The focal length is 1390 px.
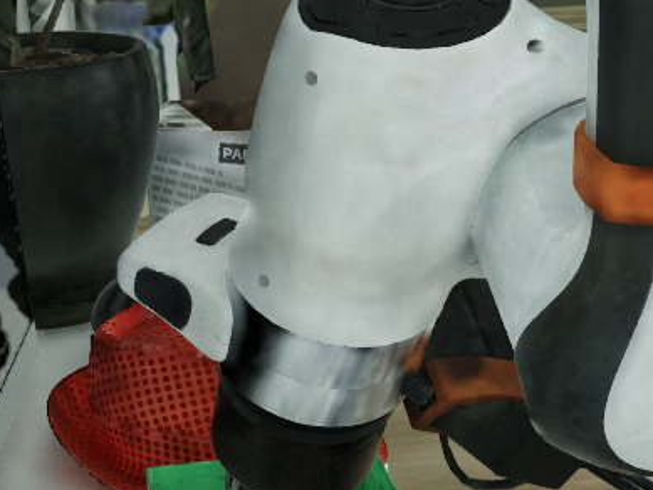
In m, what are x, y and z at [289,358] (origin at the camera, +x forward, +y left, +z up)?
(0.525, 0.014, -0.043)

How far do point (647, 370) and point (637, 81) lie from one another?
3.89 inches

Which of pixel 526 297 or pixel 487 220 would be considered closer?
pixel 526 297

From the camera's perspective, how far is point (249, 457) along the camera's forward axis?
57.4 cm

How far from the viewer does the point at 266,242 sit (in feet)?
1.67

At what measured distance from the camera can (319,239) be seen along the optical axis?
486 mm

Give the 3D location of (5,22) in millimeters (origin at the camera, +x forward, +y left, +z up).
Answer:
(1203, 274, 190)

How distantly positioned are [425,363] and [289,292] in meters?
0.10

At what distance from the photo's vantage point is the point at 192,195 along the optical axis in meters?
1.34

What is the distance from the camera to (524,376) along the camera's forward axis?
0.46 m

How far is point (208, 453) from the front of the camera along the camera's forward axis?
0.91m

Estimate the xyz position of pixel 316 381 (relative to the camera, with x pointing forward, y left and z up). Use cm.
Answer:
(52.9, 0.4, -5.2)

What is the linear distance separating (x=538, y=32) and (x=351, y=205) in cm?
8.7

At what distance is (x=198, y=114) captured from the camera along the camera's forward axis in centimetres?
145.8

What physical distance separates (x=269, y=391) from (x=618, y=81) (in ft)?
0.69

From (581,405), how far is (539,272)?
0.155ft

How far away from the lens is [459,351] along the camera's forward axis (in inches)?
23.25

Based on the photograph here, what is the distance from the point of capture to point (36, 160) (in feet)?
3.79

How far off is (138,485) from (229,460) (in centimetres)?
36.7
